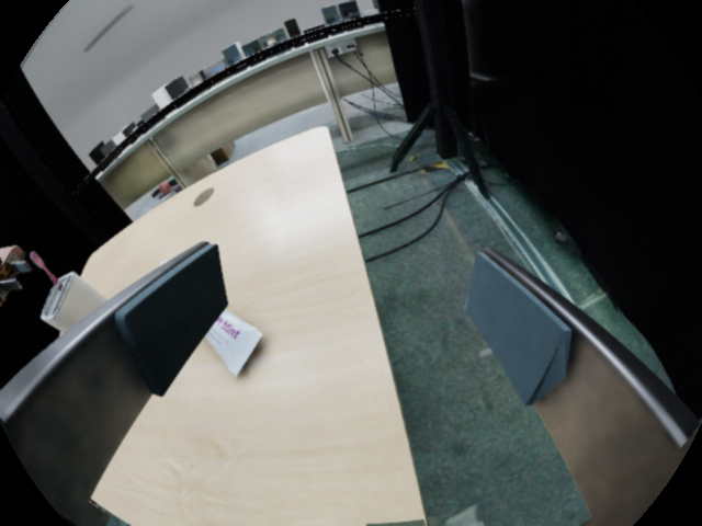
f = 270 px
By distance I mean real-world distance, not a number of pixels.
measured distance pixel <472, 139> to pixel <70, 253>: 250.5 centimeters.
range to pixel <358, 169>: 134.6 centimeters.
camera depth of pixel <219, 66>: 109.6 centimeters.
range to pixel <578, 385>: 3.1 centimeters.
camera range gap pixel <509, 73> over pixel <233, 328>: 65.0 centimeters.
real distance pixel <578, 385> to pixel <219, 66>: 175.2 centimeters.
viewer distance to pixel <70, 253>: 98.7 centimeters.
